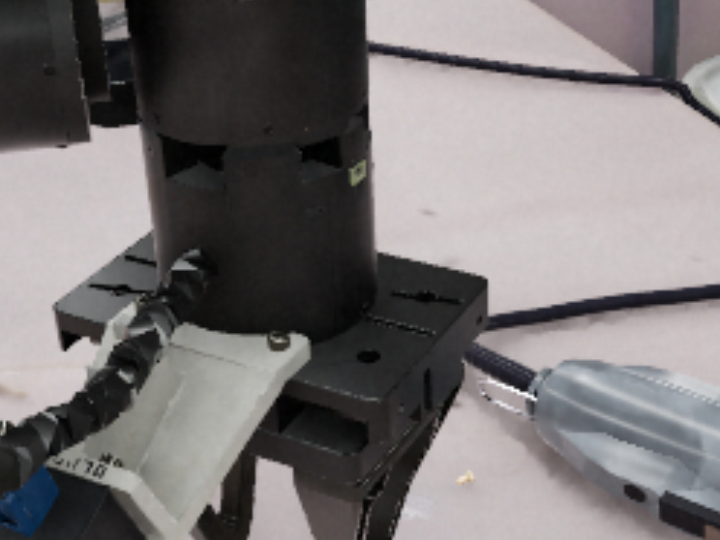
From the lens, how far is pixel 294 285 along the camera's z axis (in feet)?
1.199

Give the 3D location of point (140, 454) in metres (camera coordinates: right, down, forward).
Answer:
(-0.052, 0.043, 0.353)

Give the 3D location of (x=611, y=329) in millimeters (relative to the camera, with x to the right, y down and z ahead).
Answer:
(98, 23, 594)

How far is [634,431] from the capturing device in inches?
19.13

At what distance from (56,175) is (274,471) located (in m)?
0.261

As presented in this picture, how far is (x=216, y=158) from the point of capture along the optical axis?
1.181 ft

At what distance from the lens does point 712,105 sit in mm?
1166

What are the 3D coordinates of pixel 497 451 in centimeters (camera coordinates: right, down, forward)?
(4.8, 6.3, 52.5)

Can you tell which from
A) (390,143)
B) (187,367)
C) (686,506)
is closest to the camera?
(187,367)

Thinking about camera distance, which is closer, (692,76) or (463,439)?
(463,439)

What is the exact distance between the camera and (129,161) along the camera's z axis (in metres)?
0.733

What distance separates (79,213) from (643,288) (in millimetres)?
254

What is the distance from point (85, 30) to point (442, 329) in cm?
11.6

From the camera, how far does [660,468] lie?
1.574 feet

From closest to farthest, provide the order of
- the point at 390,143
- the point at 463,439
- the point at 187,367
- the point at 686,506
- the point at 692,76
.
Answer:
the point at 187,367 → the point at 686,506 → the point at 463,439 → the point at 390,143 → the point at 692,76

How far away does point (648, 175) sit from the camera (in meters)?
0.712

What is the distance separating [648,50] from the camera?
79.31 inches

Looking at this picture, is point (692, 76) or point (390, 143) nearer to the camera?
point (390, 143)

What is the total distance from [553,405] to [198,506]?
0.185 metres

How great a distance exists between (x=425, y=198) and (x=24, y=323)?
19.6 cm

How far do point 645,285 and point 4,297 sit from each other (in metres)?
0.264

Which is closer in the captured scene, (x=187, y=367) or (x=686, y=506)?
(x=187, y=367)

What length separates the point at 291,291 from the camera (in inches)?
14.41
